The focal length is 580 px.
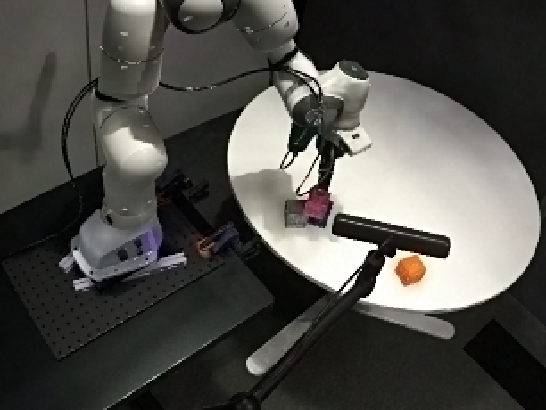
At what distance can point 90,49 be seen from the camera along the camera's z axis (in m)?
2.051

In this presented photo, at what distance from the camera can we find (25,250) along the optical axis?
1314 mm

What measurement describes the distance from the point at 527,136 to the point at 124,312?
1560 mm

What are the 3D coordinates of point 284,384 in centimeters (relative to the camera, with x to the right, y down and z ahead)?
(3.3, 64.0, 200.8)

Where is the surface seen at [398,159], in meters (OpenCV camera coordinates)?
(0.388, -0.143, 1.760)

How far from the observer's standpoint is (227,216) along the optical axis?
2472mm

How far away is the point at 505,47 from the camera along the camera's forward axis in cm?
191.5

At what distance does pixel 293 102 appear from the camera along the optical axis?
3.793 feet

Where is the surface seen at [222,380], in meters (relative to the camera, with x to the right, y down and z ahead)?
(-0.189, 0.617, 1.984)

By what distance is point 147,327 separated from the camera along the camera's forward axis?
4.089 feet

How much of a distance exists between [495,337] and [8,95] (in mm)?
2138

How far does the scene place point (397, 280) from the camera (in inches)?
57.24

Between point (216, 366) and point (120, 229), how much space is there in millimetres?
960

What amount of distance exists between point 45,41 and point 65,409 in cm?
132.0

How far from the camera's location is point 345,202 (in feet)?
5.278

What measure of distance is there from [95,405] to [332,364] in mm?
1157

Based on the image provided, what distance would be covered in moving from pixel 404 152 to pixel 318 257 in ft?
1.731

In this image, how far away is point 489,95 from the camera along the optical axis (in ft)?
6.762
